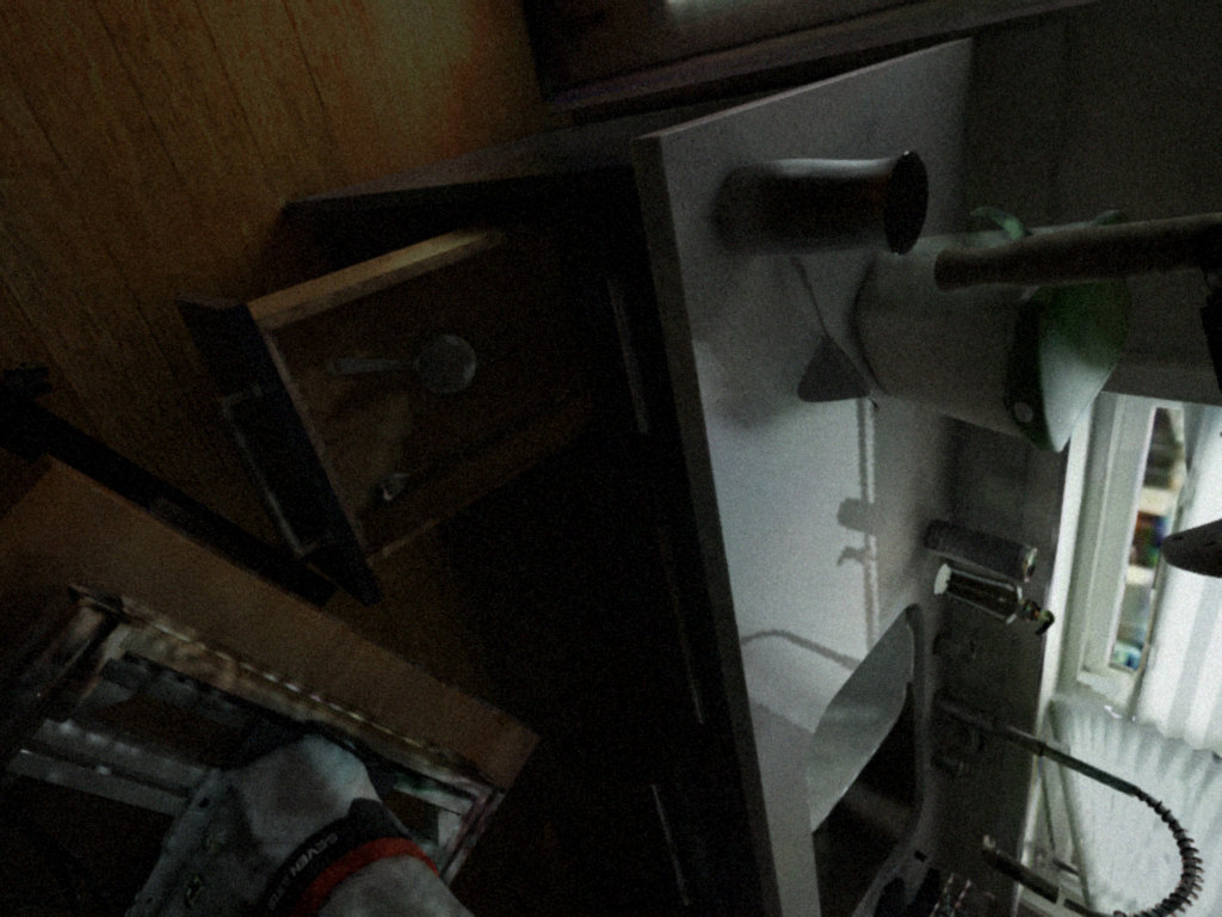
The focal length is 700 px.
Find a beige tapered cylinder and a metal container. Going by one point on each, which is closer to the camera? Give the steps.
Beige tapered cylinder: pixel (1167, 248), depth ≈ 45.0 cm
Metal container: pixel (853, 202), depth ≈ 54.8 cm
Comparison: 45.0 < 54.8
Answer: beige tapered cylinder
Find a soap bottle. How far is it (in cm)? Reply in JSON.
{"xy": [1006, 602], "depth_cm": 117.4}
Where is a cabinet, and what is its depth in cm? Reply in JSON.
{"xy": [622, 724], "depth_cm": 124.8}
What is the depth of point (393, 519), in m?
0.771
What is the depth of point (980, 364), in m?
0.759
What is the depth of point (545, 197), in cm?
76.1
